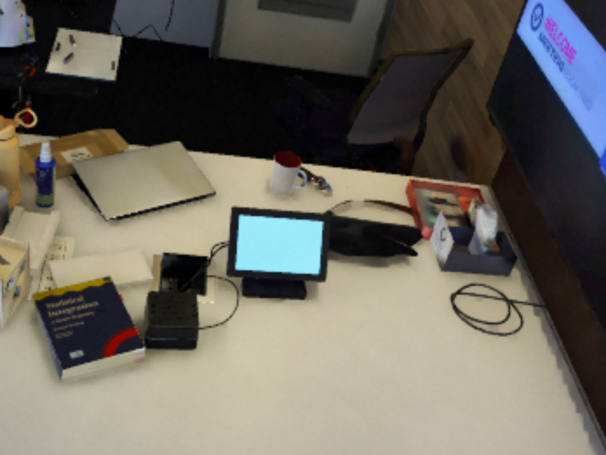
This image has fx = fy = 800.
which one is more distant the silver laptop near (143, 173) or the thick blue book near (75, 312)
silver laptop

which one is more distant the black touchscreen monitor near (265, 248) or the red tray near (467, 196)
red tray

which one is more distant the black bag near (377, 232) or the chair near (329, 124)
chair

which one is more distant the caddy near (450, 243) or the surface at (74, 318)
caddy near (450, 243)

which one is more distant the surface at (415, 187) or the surface at (356, 356)
surface at (415, 187)

Looking at this photo, what's the depth of the surface at (366, 328), in feet? Number only.
6.7

Between the surface at (453, 440) and the surface at (20, 194), which is nearer the lens?
surface at (453, 440)

